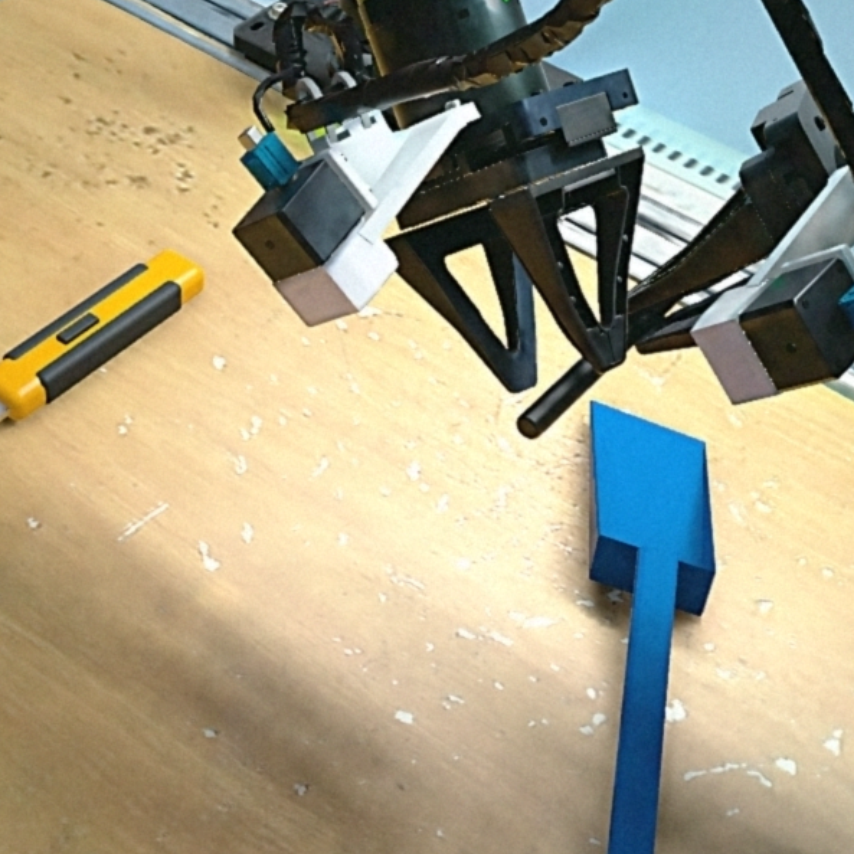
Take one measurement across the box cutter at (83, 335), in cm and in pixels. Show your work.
Physical span: about 3.4 cm
Opposite edges: (67, 311), (103, 364)
Span in the image = sqrt((103 - 67)^2 + (364 - 311)^2) = 64 px
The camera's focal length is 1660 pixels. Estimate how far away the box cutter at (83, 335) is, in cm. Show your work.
Distance from the camera = focal length * physical span / span in the image = 1660 * 3.4 / 64 = 88.2 cm
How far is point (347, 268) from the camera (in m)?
0.554
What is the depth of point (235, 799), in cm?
68.0
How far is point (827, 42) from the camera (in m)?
1.084
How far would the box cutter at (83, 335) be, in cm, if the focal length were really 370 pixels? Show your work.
Distance from the camera = focal length * physical span / span in the image = 370 * 3.4 / 64 = 19.7 cm
